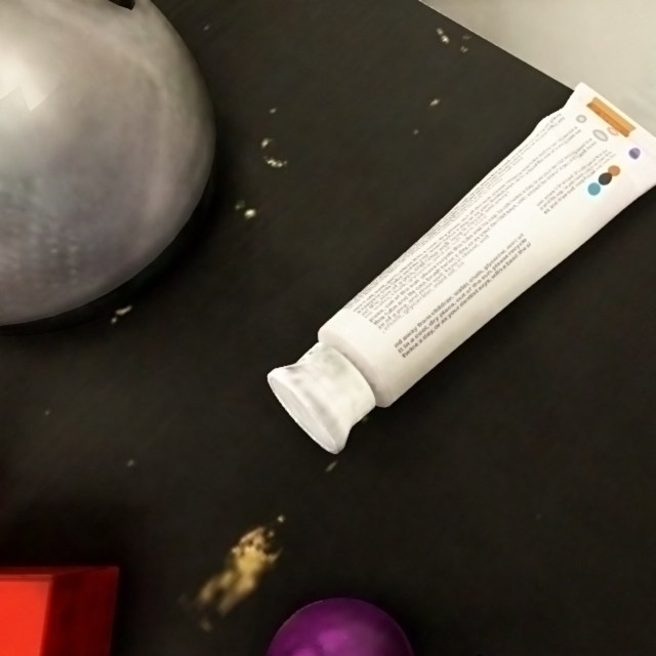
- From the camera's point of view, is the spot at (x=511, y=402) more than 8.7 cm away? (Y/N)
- Y
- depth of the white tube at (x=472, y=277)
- approximately 18 cm
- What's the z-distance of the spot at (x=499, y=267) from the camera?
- approximately 18 cm
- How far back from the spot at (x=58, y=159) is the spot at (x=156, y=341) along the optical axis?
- approximately 5 cm
